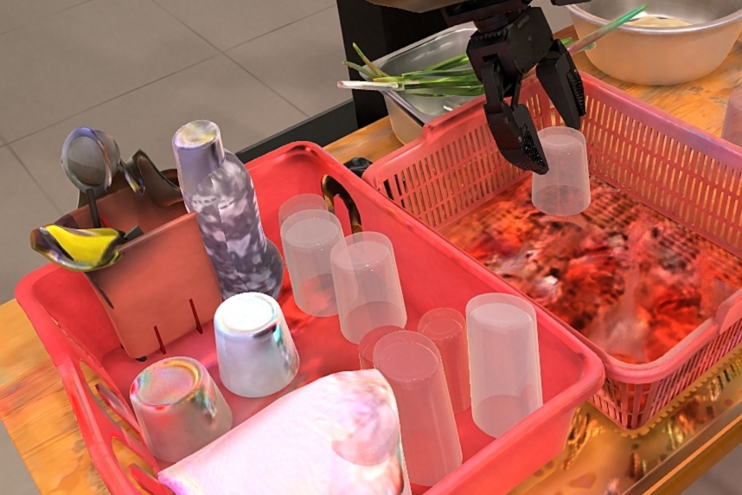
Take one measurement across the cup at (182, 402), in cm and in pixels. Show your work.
Physical size ≈ 7.1 cm
Edge pixels: (140, 427), (215, 384)
Size in pixels = √((215 - 140)² + (427 - 384)²) = 86 px
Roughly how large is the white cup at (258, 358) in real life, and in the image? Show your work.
Physical size ≈ 9.6 cm
Edge pixels: (250, 292), (263, 396)
Size in pixels = √((263 - 250)² + (396 - 292)²) = 105 px
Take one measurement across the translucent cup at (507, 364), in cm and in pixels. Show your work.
Physical size ≈ 6.0 cm
Edge pixels: (468, 367), (539, 362)
Size in pixels = √((539 - 468)² + (367 - 362)²) = 71 px
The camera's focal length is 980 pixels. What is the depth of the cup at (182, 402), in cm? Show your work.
Distance from the camera = focal length × physical size / size in pixels = 980 × 7.1 / 86 = 80.9 cm
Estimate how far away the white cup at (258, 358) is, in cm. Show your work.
Distance from the camera = focal length × physical size / size in pixels = 980 × 9.6 / 105 = 89.6 cm
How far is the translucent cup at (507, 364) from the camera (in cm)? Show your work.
Distance from the camera = focal length × physical size / size in pixels = 980 × 6.0 / 71 = 82.8 cm
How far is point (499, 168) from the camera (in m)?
1.11
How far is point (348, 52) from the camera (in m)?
1.68
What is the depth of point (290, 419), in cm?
69.4
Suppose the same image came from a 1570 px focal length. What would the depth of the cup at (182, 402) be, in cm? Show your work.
Distance from the camera = focal length × physical size / size in pixels = 1570 × 7.1 / 86 = 129.6 cm
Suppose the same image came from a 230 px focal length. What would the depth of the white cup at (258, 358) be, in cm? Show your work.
Distance from the camera = focal length × physical size / size in pixels = 230 × 9.6 / 105 = 21.0 cm
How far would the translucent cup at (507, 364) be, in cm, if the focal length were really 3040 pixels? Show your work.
Distance from the camera = focal length × physical size / size in pixels = 3040 × 6.0 / 71 = 256.9 cm
